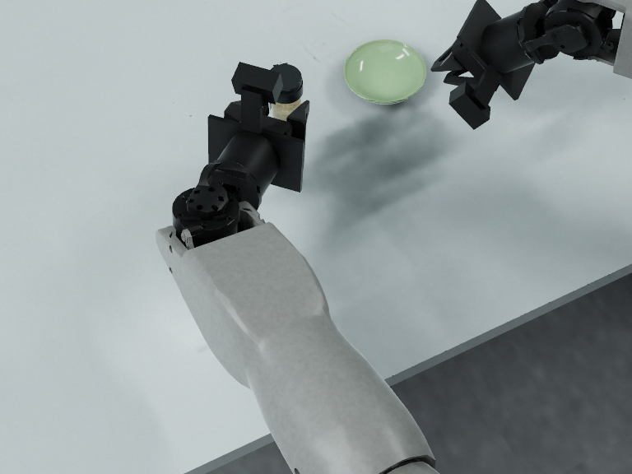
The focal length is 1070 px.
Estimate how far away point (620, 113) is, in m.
1.301
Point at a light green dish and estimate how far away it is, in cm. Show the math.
Position in the image: (385, 67)
Edges: (343, 72), (426, 72)
Size in the image = 426 − 343 = 83 px
True size ≈ 10.0 cm
Depth = focal length × true size ÷ size in the image = 1070 × 10.0 ÷ 83 = 128.9 cm
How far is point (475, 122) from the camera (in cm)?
114.2
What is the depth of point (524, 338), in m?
2.029
